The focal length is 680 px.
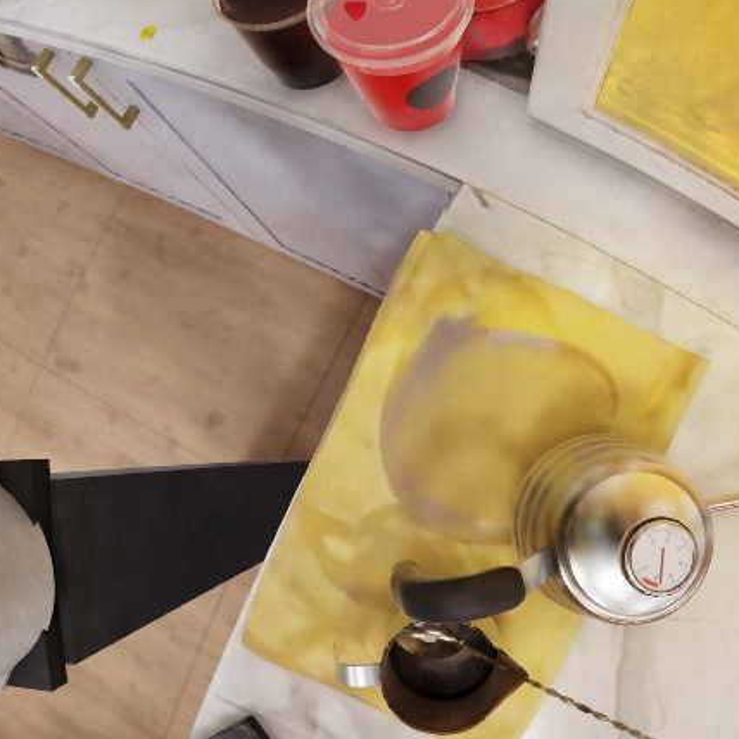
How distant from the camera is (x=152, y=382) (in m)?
1.354

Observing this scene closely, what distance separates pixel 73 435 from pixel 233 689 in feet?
3.556

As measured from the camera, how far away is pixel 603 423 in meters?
0.417

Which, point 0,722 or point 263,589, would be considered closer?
point 263,589

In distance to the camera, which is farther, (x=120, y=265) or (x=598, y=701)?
(x=120, y=265)

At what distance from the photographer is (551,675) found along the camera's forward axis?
402 millimetres

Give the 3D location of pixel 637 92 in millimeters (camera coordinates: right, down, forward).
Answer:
(143, -162, 345)

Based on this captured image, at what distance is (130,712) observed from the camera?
50.65 inches

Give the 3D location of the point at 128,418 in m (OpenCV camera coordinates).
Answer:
(-0.498, 0.087, 1.354)

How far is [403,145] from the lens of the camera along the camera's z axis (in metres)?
0.460

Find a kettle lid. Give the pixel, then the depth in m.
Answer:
[646,537], 0.265 m

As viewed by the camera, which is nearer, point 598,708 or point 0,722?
point 598,708

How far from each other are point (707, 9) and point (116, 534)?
55.5 cm

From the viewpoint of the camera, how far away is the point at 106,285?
1.397 meters

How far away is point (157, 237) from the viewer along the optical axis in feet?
4.564

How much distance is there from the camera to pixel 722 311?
0.415 meters

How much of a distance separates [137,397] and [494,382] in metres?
1.082

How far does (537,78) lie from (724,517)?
307 mm

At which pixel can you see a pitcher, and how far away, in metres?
[484, 686], 0.393 metres
